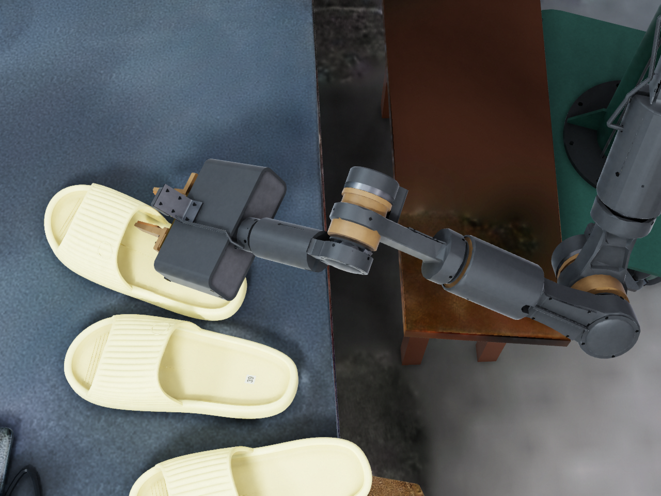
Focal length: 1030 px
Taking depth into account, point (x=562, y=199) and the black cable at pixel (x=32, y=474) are 1103 millimeters apart.
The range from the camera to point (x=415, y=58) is 1741 millimeters.
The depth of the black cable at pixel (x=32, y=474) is 1096 millimeters.
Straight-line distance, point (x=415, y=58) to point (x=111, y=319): 820 millimeters.
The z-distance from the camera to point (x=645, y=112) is 992 millimeters.
